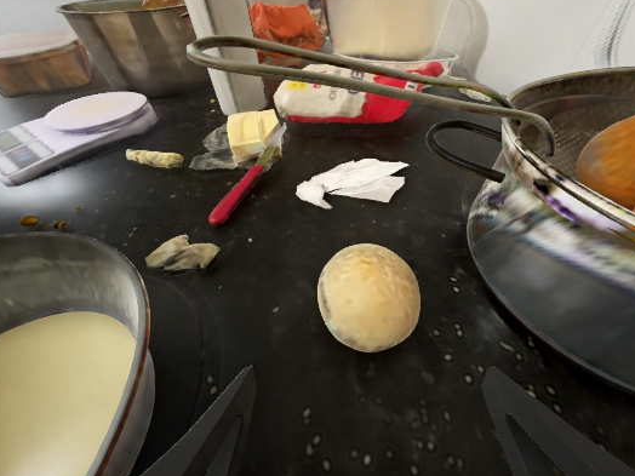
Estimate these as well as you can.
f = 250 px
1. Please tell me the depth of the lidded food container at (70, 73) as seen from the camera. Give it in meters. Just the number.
0.589
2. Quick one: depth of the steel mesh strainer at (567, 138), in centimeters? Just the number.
21.3
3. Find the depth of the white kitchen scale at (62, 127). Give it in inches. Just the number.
15.6
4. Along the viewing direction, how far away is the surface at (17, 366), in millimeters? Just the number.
180
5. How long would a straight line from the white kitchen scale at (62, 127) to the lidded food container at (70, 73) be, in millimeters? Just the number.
333
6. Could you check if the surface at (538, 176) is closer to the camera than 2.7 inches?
No.
